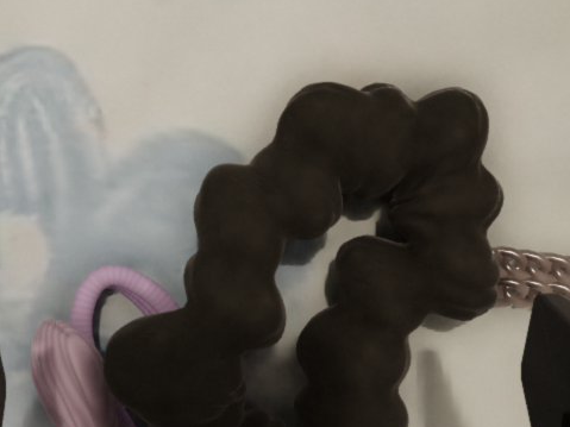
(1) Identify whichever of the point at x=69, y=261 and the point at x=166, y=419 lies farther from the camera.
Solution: The point at x=69, y=261.
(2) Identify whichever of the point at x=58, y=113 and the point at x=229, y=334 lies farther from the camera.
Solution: The point at x=58, y=113.
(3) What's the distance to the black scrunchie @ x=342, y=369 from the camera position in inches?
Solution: About 6.3 inches.
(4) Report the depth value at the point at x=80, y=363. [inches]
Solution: About 6.3 inches.
